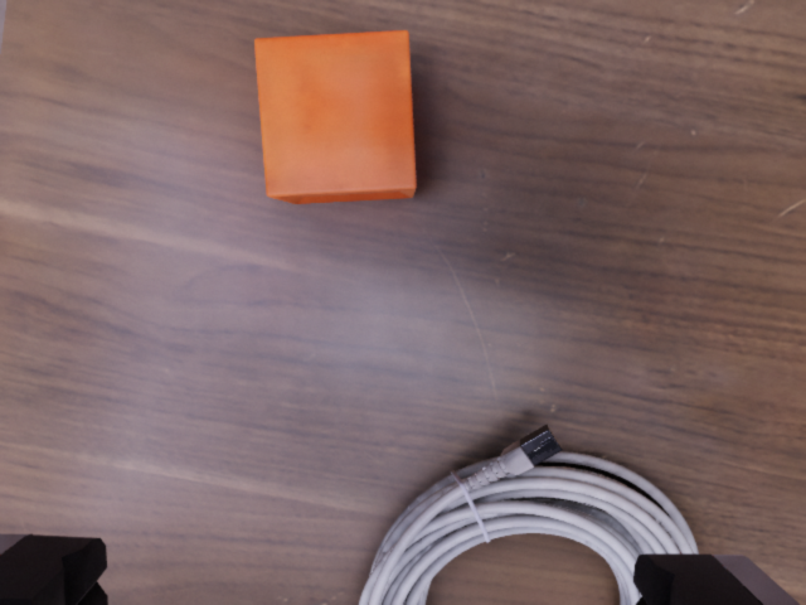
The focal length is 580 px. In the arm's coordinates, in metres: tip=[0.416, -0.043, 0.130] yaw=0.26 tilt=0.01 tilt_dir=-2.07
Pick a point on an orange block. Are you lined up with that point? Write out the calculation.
Orange block: at (346, 90)
Where the gripper would land: (391, 349)
Gap right in the picture ≈ -0.019 m
Gap up in the picture ≈ 0.100 m
Picture right, in the arm's axes = (cos(yaw), sin(yaw)) = (cos(0.26), sin(0.26)) = (0.966, 0.257)
Picture up, in the arm's axes = (-sin(yaw), cos(yaw)) = (-0.257, 0.966)
Move = gap right * picture right + gap up * picture up = -0.019 * (0.966, 0.257) + 0.100 * (-0.257, 0.966) = (-0.044, 0.092) m
New position = tip + move = (0.416, -0.043) + (-0.044, 0.092) = (0.372, 0.049) m
Distance to move = sqrt((-0.044)^2 + 0.092^2) = 0.102 m
Lined up (within 0.02 m)? 0.102 >= 0.02, so no
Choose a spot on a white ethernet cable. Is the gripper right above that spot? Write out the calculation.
White ethernet cable: at (441, 532)
Where the gripper would land: (391, 349)
Gap right in the picture ≈ 0.024 m
Gap up in the picture ≈ -0.077 m
Picture right, in the arm's axes = (cos(yaw), sin(yaw)) = (cos(0.26), sin(0.26)) = (0.966, 0.257)
Picture up, in the arm's axes = (-sin(yaw), cos(yaw)) = (-0.257, 0.966)
Move = gap right * picture right + gap up * picture up = 0.024 * (0.966, 0.257) + (-0.077) * (-0.257, 0.966) = (0.043, -0.068) m
New position = tip + move = (0.416, -0.043) + (0.043, -0.068) = (0.459, -0.111) m
Distance to move = sqrt(0.043^2 + (-0.068)^2) = 0.080 m
Lined up (within 0.02 m)? 0.080 >= 0.02, so no
